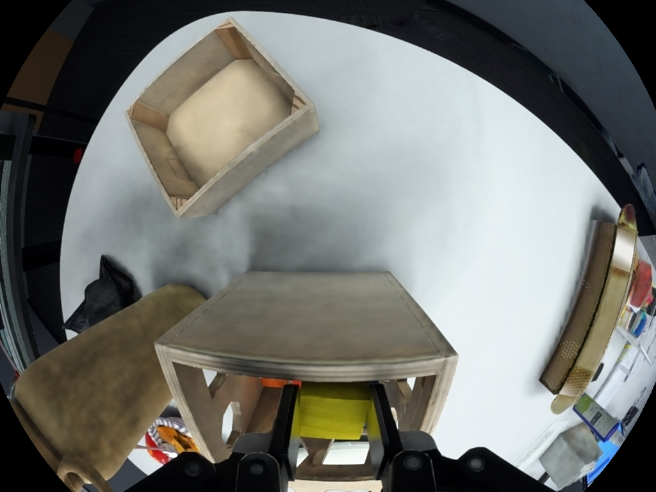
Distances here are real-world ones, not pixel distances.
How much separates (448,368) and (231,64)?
0.30 m

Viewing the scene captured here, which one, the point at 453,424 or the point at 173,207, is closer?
the point at 173,207

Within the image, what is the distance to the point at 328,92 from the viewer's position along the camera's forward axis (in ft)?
0.66

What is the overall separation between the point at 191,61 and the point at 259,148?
0.13 metres

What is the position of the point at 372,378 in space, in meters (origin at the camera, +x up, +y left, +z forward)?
(-0.053, -0.018, 0.087)

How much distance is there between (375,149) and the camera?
20.8 centimetres

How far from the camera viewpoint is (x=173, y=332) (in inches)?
4.01

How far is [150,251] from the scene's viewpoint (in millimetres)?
229

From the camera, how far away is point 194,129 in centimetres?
20.3

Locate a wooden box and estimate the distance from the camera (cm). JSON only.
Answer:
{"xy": [225, 96], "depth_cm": 19.8}

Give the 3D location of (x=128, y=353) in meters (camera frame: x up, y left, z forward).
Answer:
(-0.073, 0.135, 0.115)

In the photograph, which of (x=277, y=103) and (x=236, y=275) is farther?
(x=236, y=275)

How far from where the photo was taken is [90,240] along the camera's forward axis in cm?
23.1

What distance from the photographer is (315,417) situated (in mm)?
85

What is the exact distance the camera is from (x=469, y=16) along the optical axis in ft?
2.33

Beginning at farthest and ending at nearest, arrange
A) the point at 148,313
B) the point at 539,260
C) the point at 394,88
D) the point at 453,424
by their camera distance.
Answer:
the point at 453,424 → the point at 539,260 → the point at 394,88 → the point at 148,313

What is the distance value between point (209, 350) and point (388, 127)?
21.9cm

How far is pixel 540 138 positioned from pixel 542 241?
125mm
